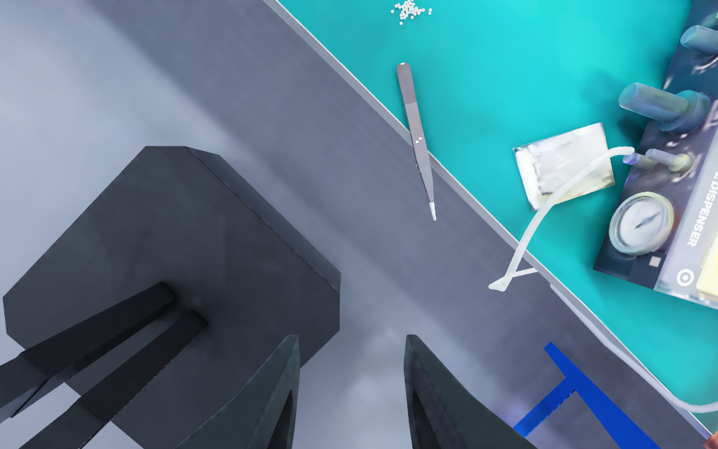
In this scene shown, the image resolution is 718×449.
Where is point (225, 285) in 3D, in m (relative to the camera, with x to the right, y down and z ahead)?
(-0.310, 0.141, 0.810)

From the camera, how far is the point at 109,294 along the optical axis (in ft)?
2.64

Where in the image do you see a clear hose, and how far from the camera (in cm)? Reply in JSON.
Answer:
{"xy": [558, 193], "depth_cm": 25.5}

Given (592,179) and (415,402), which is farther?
(592,179)

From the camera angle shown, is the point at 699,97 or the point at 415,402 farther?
the point at 699,97

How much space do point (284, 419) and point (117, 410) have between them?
0.56 meters

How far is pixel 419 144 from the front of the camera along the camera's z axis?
0.861ft

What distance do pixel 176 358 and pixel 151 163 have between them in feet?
1.49

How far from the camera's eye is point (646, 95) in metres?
0.23

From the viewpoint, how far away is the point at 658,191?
242 mm

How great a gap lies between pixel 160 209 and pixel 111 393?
40.4 cm

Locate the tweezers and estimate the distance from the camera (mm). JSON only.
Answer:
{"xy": [411, 99], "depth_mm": 262}

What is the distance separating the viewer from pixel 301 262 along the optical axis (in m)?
0.81

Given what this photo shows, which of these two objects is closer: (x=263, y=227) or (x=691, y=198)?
(x=691, y=198)

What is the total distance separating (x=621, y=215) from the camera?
26.3 cm

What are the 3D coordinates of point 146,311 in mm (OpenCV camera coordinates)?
(-420, 171, 691)

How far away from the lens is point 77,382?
0.82 m

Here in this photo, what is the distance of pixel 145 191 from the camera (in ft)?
2.57
